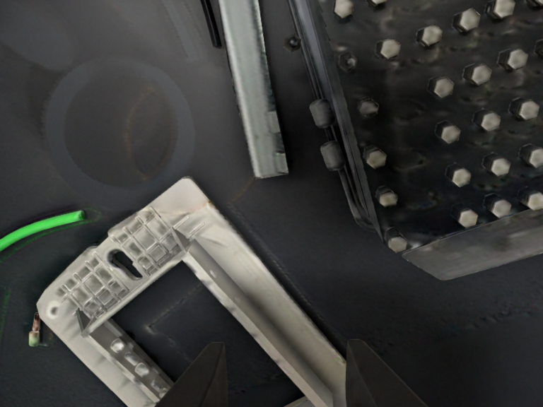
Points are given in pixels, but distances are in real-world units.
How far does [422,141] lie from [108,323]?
0.118 metres

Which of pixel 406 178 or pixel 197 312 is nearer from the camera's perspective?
pixel 406 178

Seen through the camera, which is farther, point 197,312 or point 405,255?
point 197,312

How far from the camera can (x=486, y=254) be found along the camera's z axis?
0.460 feet

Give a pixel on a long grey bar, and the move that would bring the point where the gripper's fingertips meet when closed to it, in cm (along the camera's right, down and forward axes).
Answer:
(261, 124), offset (-0.6, -5.6, 4.7)

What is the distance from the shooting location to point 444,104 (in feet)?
0.435

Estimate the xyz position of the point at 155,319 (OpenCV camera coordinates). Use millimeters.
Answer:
(-39, 39, 193)

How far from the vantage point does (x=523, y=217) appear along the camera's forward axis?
138mm

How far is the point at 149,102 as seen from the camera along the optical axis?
0.175 m

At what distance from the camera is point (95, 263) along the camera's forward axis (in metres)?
0.184

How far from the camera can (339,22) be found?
128mm

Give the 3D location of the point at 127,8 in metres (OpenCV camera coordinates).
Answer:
(-0.042, -0.057, 0.168)

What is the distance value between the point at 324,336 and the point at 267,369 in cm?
2.3

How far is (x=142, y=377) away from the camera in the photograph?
18.5 cm

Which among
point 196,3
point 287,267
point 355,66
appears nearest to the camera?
point 355,66

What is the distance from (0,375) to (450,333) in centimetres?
15.5

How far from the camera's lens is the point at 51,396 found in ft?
0.654

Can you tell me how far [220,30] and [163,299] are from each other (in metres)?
0.088
